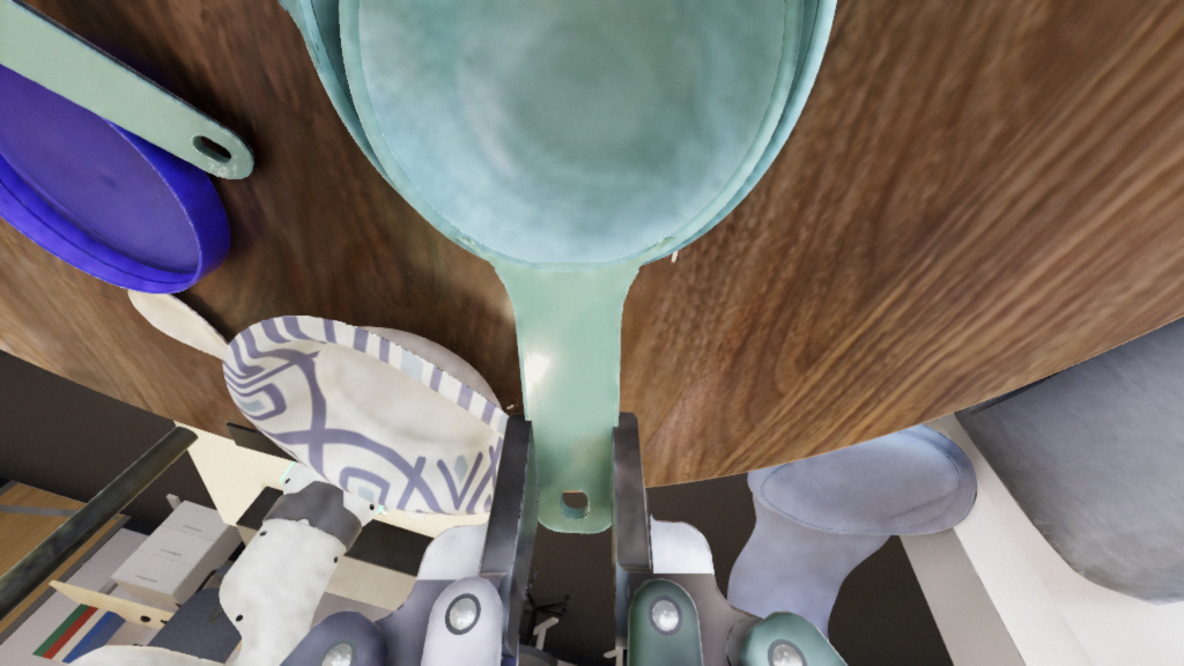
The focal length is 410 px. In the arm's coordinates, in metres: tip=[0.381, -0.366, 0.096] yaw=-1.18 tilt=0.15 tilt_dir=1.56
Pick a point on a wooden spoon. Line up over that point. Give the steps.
Wooden spoon: pixel (200, 333)
Going straight down, the gripper lands at: (605, 285)
Error right in the picture ≈ -0.217 m
Error up in the picture ≈ -0.048 m
Picture right, in the arm's axes = (cos(yaw), sin(yaw)) = (cos(-1.18), sin(-1.18)) = (0.381, -0.925)
Picture up, in the arm's axes = (-sin(yaw), cos(yaw)) = (0.925, 0.381)
Move = error right * picture right + error up * picture up = -0.217 * (0.381, -0.925) + (-0.048) * (0.925, 0.381) = (-0.127, 0.182) m
New position = tip + move = (0.381, -0.366) + (-0.127, 0.182) = (0.254, -0.184) m
Distance to move = sqrt((-0.127)^2 + 0.182^2) = 0.222 m
Lined up to begin with (within 0.02 m)? 0.222 >= 0.02, so no
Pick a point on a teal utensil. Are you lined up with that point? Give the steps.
Teal utensil: pixel (21, 41)
Going straight down, the gripper lands at: (605, 285)
Error right in the picture ≈ -0.168 m
Error up in the picture ≈ 0.081 m
Picture right, in the arm's axes = (cos(yaw), sin(yaw)) = (cos(-1.18), sin(-1.18)) = (0.381, -0.925)
Picture up, in the arm's axes = (-sin(yaw), cos(yaw)) = (0.925, 0.381)
Move = error right * picture right + error up * picture up = -0.168 * (0.381, -0.925) + 0.081 * (0.925, 0.381) = (0.011, 0.186) m
New position = tip + move = (0.381, -0.366) + (0.011, 0.186) = (0.392, -0.180) m
Distance to move = sqrt(0.011^2 + 0.186^2) = 0.186 m
Lined up (within 0.02 m)? 0.186 >= 0.02, so no
